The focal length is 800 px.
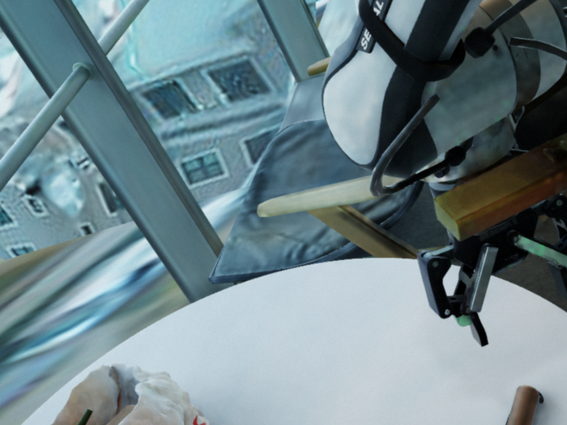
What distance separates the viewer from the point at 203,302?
131.3cm

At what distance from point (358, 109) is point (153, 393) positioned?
2.002 feet

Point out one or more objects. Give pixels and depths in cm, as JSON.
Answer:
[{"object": "flashlight", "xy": [523, 399], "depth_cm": 86.3}]

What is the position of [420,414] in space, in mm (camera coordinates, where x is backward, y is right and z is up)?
(-940, 161, -239)

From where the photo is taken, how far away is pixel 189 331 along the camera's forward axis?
4.159ft

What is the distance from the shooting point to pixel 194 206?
2267 mm

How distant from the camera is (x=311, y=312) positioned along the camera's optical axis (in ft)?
3.857

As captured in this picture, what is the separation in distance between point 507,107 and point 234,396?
0.677 m

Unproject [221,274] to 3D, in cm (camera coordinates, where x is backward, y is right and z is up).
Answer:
(-206.5, -16.0, -15.9)

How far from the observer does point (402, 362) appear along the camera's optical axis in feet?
3.340

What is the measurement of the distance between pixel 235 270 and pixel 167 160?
1.224 feet

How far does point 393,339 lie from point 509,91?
575 mm

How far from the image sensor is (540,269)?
2.100 m

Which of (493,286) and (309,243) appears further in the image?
(309,243)

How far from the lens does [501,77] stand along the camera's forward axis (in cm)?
53.2

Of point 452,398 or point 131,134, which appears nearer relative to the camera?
point 452,398

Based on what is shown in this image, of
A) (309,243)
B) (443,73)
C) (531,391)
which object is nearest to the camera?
(443,73)

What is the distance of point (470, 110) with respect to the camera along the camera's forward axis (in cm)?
53.1
